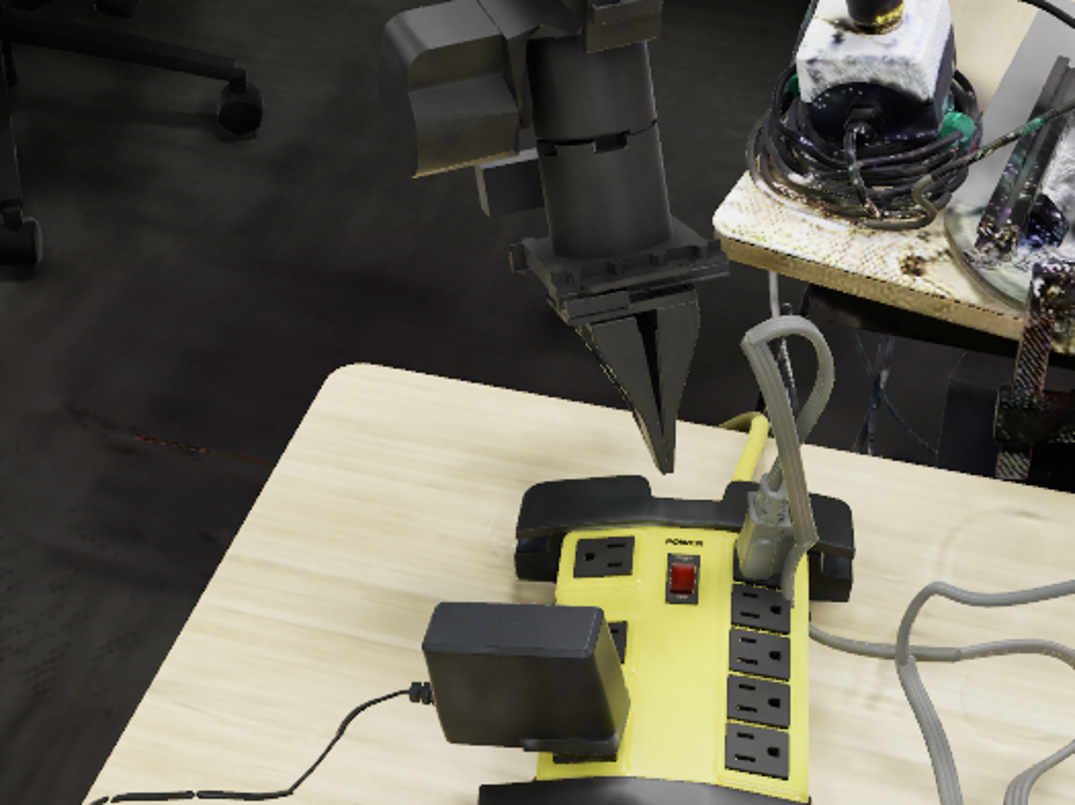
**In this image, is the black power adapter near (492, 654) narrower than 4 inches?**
yep

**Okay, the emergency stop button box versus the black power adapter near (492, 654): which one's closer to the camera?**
the black power adapter

